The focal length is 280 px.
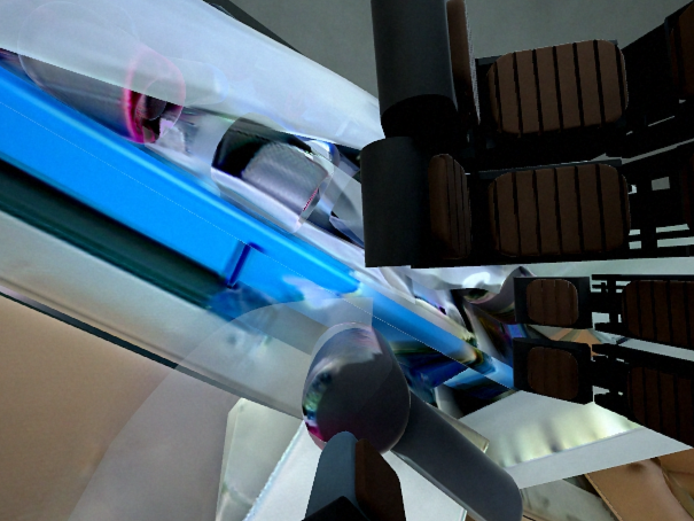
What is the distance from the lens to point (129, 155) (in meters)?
0.158

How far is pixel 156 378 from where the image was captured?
15.1 centimetres

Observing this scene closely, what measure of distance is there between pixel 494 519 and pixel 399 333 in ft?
0.390

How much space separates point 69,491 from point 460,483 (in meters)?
0.183

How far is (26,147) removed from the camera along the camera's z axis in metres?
0.185

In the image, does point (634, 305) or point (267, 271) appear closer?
point (634, 305)

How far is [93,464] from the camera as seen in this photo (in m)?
0.120

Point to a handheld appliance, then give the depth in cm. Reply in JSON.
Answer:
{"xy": [390, 414], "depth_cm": 13.8}

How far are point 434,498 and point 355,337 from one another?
10.3 cm

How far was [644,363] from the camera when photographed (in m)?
0.086

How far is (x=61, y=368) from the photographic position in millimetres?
134

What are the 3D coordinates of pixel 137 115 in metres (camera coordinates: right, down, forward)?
(-0.130, -0.090, 0.173)

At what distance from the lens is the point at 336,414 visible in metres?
0.137

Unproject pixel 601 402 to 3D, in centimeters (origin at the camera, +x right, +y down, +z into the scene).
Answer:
(9.2, 5.1, 9.9)

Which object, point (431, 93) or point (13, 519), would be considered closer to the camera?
point (431, 93)

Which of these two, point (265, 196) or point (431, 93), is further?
point (265, 196)

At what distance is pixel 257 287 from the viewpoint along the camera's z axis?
0.744ft

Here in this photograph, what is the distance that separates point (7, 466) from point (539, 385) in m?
0.206
